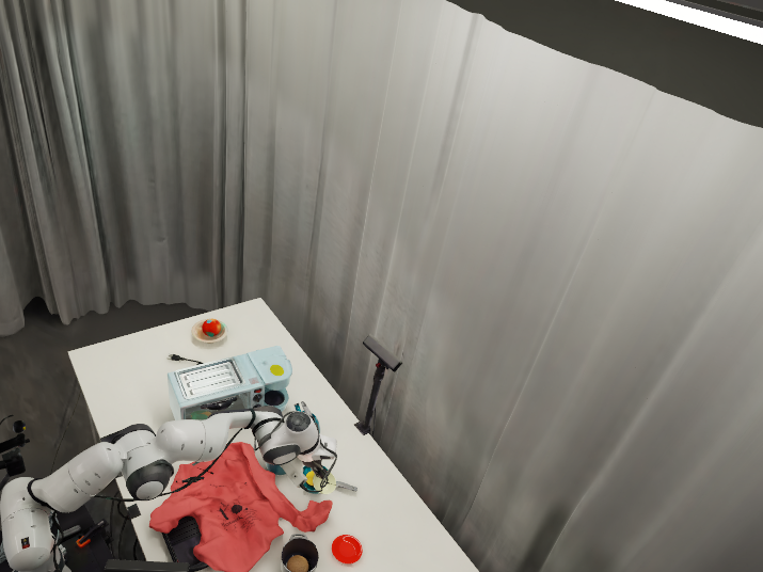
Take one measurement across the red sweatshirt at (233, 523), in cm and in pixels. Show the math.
Physical size ≈ 38.8 cm
Edges: (206, 563), (270, 471)
Size in the image = √((270 - 206)² + (563 - 471)²) = 112 px
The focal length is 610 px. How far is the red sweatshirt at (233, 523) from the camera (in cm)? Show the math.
Depth = focal length · physical size / size in the image = 610 · 38.8 / 112 = 211.3 cm
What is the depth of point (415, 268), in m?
2.02
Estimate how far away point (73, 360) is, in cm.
252.8
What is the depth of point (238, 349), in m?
2.65
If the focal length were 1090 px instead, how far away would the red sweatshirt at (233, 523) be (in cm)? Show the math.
Depth = focal length · physical size / size in the image = 1090 · 38.8 / 112 = 377.6 cm
